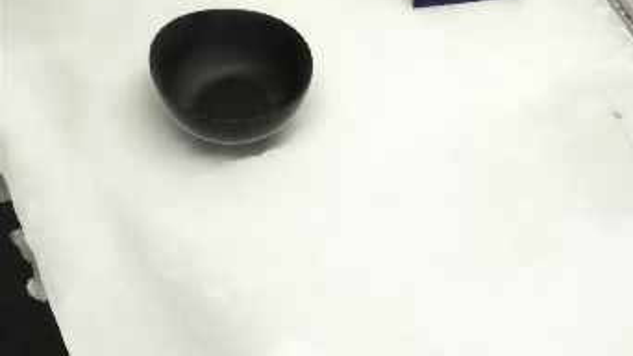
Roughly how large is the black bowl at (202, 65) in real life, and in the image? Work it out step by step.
Actual size ≈ 16.8 cm
Opposite edges: (151, 76), (312, 76)
Size in pixels = 312 − 151 = 161 px
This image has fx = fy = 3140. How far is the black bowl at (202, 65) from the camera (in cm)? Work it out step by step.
Distance = focal length × actual size / size in pixels = 3140 × 16.8 / 161 = 327.7 cm
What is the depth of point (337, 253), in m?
3.187
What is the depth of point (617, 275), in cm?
317.2
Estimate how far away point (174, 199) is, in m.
3.236
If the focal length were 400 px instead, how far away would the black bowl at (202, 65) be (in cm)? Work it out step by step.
Distance = focal length × actual size / size in pixels = 400 × 16.8 / 161 = 41.7 cm
